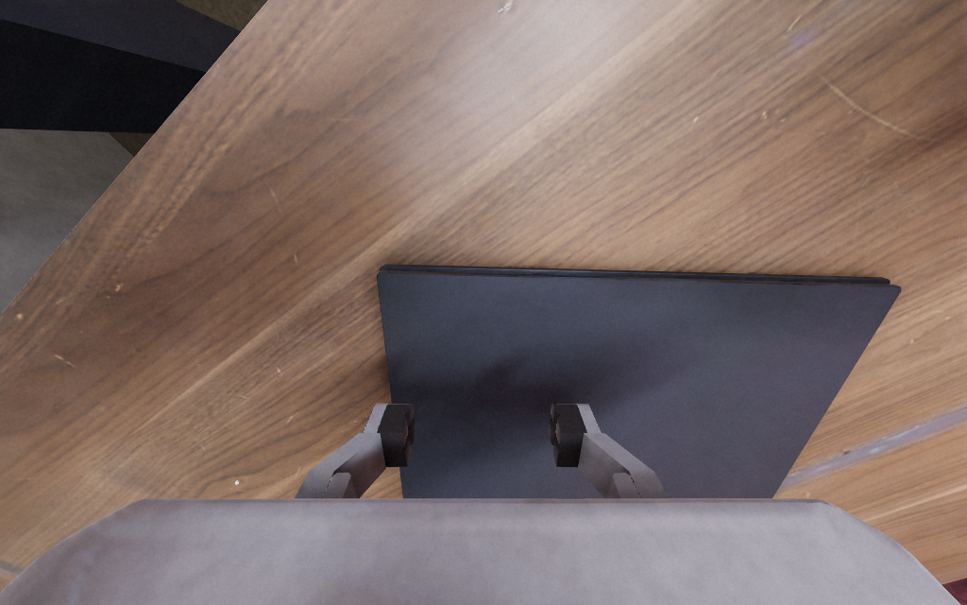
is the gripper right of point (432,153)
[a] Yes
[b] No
[a] Yes
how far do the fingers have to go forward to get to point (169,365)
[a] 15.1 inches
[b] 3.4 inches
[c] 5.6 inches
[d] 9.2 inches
[b] 3.4 inches
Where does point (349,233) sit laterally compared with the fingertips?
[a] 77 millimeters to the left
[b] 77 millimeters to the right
[a] 77 millimeters to the left
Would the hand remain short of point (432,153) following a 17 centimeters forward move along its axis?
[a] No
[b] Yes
[a] No
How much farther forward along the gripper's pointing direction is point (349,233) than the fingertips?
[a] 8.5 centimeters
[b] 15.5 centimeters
[a] 8.5 centimeters
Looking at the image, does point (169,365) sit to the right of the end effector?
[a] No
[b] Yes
[a] No
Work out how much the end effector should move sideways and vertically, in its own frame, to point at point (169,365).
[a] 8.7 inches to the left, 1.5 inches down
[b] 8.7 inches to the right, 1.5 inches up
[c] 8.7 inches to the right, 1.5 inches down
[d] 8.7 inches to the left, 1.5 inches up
[a] 8.7 inches to the left, 1.5 inches down
